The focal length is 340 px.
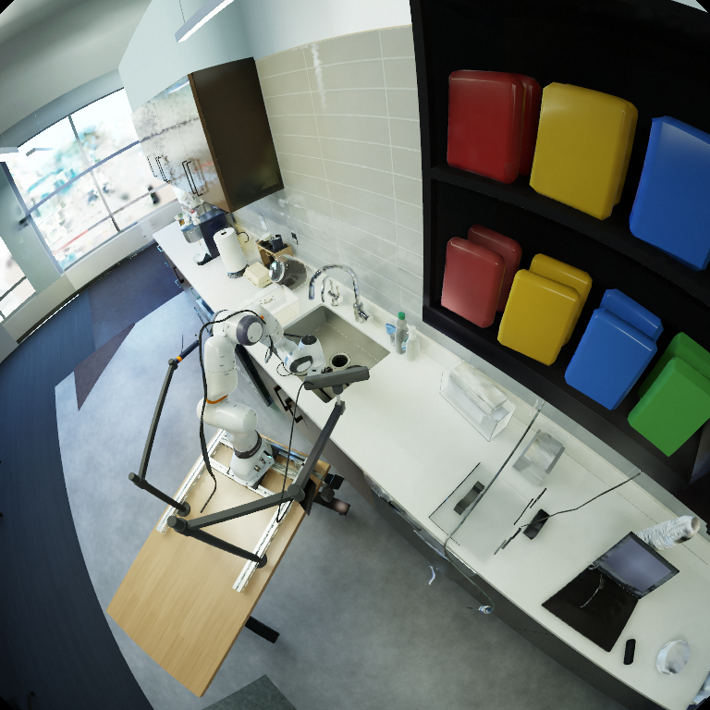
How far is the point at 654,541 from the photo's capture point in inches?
26.10

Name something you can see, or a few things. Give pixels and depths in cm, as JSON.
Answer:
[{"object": "clear holder", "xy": [478, 409], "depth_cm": 119.6}, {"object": "laptop", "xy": [648, 569], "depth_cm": 65.8}, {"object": "jar", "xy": [293, 264], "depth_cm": 190.4}]

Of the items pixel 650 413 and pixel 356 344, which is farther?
pixel 356 344

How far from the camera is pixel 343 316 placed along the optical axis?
1807 millimetres

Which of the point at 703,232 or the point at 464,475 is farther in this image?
the point at 464,475

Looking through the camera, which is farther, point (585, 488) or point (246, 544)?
point (246, 544)

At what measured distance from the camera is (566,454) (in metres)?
1.14

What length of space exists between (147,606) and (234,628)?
1.431ft

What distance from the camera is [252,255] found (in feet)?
7.83

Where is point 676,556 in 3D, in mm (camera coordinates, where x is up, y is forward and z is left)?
(-795, 726, -1264)

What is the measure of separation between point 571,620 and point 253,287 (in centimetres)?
236.5

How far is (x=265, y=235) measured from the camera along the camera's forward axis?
81.67 inches

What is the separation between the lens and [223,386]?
1.08m

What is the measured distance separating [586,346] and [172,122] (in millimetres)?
2198

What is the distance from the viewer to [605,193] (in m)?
0.35

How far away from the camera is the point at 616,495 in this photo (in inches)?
38.32

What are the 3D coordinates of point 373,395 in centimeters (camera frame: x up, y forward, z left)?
(-17.3, 145.5, -8.2)

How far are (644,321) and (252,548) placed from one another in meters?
1.46
